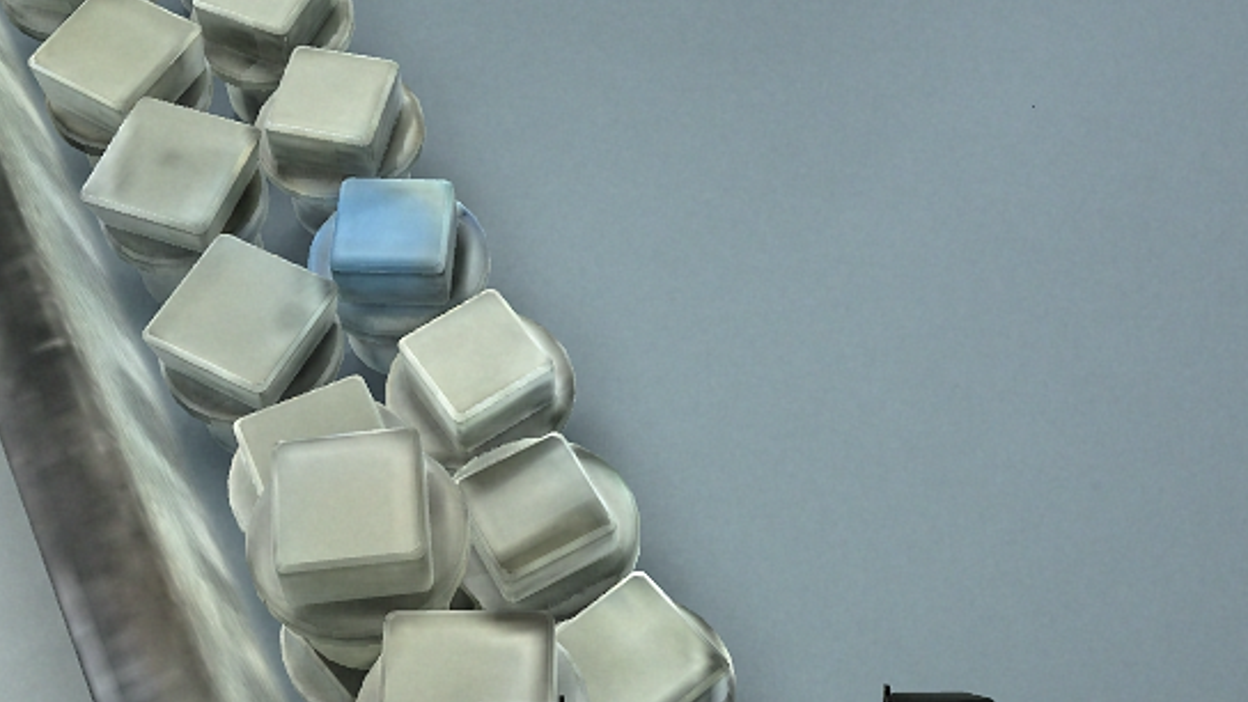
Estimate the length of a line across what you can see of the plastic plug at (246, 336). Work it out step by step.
Actual size: about 2.6 cm
Opposite edges: (179, 404), (311, 272)
Size in pixels = sqrt((311 - 179)^2 + (404 - 272)^2) = 187 px
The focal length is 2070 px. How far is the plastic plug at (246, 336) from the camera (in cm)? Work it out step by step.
Depth = focal length * actual size / size in pixels = 2070 * 2.6 / 187 = 28.8 cm
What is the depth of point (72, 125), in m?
0.32
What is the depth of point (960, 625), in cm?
29.2
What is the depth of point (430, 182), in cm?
30.2
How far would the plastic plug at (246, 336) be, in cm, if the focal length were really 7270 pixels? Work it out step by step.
Depth = focal length * actual size / size in pixels = 7270 * 2.6 / 187 = 101.1 cm
